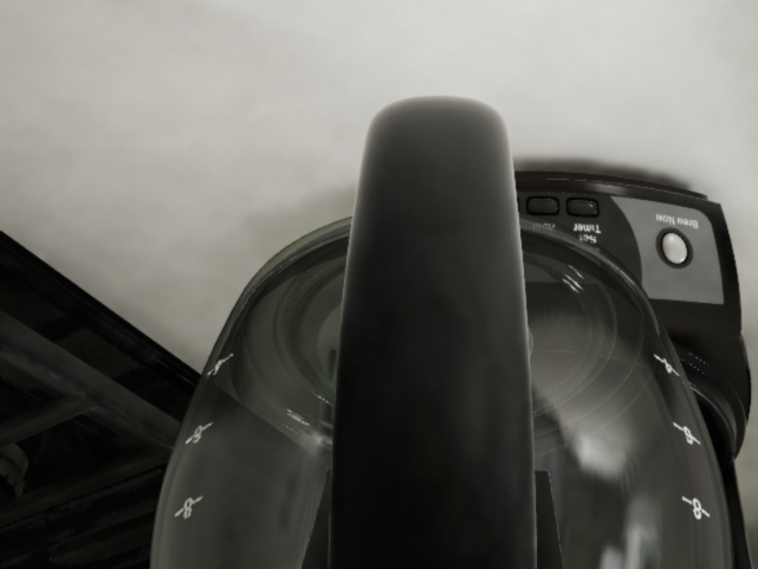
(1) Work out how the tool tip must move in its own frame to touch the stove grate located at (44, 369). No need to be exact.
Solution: Left: 17 cm / down: 8 cm / forward: 18 cm.
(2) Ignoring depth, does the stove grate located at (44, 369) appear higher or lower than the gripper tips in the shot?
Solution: Higher.
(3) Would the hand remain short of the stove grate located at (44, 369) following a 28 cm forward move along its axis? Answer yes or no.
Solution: No.
